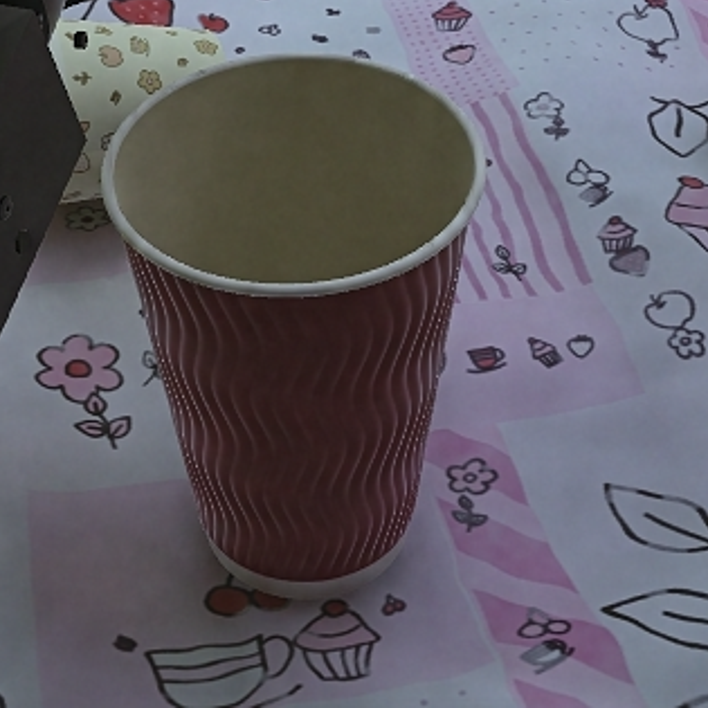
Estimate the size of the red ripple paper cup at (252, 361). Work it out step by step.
Real size ≈ 13.7 cm
Edge pixels: (212, 548), (320, 51)
Size in pixels = sqrt((320 - 212)^2 + (548 - 51)^2) = 509 px
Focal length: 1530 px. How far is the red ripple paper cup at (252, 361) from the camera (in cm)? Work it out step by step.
Distance = focal length * real size / size in pixels = 1530 * 13.7 / 509 = 41.2 cm
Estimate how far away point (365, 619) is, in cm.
41.4
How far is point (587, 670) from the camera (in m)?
0.387
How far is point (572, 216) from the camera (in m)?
0.531
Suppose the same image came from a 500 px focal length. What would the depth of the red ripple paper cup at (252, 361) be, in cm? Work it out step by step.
Distance = focal length * real size / size in pixels = 500 * 13.7 / 509 = 13.5 cm
